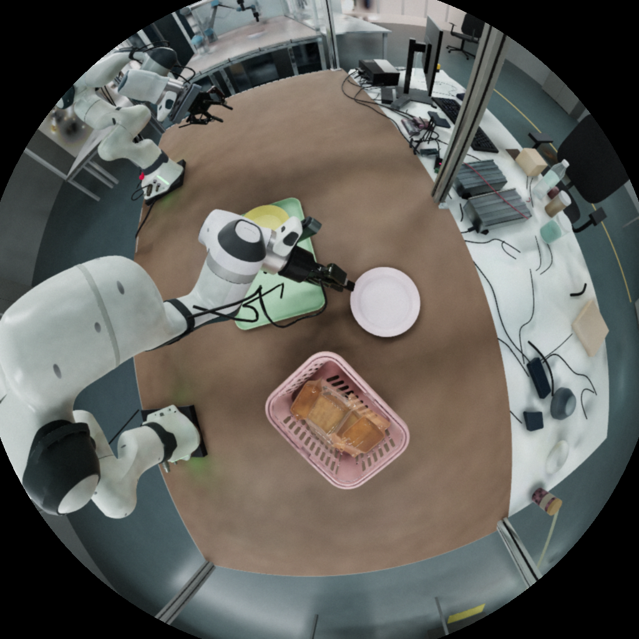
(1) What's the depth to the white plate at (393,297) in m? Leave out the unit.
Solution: 0.599
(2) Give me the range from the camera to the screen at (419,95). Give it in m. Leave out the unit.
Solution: 0.718
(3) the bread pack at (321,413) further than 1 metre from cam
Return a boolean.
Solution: false
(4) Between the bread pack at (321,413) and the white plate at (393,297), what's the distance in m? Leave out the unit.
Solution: 0.346
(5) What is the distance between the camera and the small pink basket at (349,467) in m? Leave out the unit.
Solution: 0.479
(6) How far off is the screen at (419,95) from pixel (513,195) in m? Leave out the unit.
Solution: 0.739
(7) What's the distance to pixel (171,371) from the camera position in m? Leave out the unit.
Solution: 0.662
